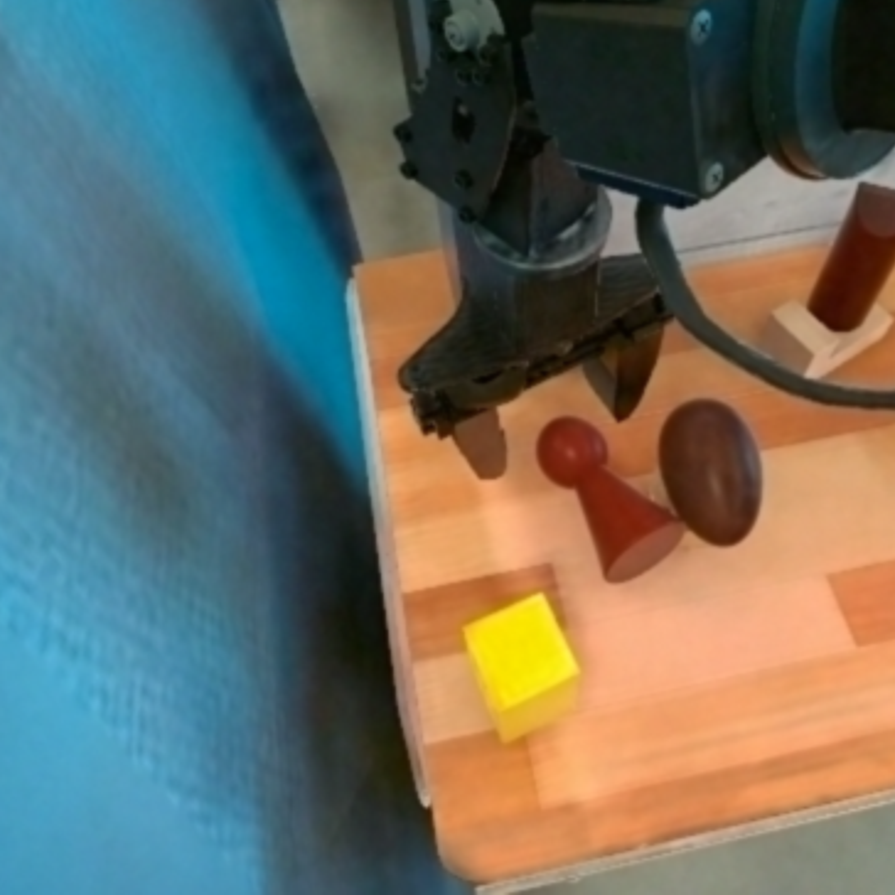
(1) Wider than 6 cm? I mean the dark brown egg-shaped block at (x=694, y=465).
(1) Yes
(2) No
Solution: 2
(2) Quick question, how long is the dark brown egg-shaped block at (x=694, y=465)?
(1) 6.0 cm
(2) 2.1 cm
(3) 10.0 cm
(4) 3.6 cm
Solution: 1
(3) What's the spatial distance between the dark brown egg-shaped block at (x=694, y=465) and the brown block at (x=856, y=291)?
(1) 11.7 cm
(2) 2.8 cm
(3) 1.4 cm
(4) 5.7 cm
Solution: 1
